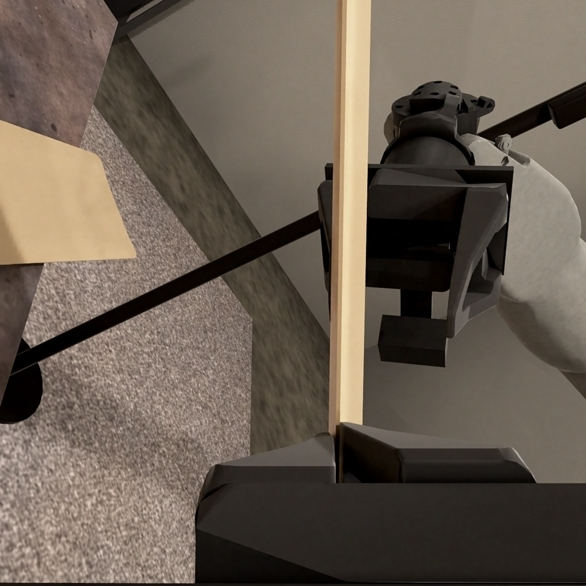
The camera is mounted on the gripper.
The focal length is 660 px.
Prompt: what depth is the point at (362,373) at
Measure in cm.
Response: In camera coordinates, the point at (362,373) has a depth of 27.5 cm.

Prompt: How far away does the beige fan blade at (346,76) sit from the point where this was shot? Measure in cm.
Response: The camera is separated from the beige fan blade at (346,76) by 19.8 cm.

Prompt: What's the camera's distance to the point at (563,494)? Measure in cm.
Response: The camera depth at the point at (563,494) is 9.2 cm.

